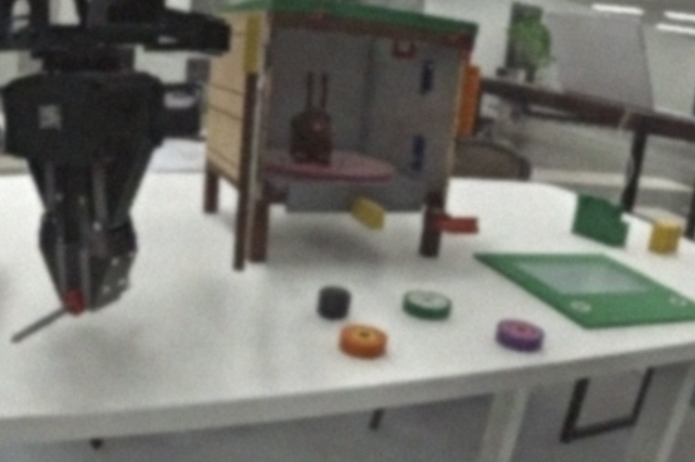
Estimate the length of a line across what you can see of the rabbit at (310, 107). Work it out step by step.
Real span ≈ 8.4 cm
Edges: (310, 71), (310, 162)
Span in the image = 162 - 71 = 91 px
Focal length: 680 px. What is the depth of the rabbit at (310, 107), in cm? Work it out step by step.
Depth = focal length · real span / span in the image = 680 · 8.4 / 91 = 62.8 cm
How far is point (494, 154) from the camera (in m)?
1.997
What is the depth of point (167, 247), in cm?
58.5
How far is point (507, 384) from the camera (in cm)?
42.6
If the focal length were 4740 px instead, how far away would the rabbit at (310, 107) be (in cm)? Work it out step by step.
Depth = focal length · real span / span in the image = 4740 · 8.4 / 91 = 437.5 cm
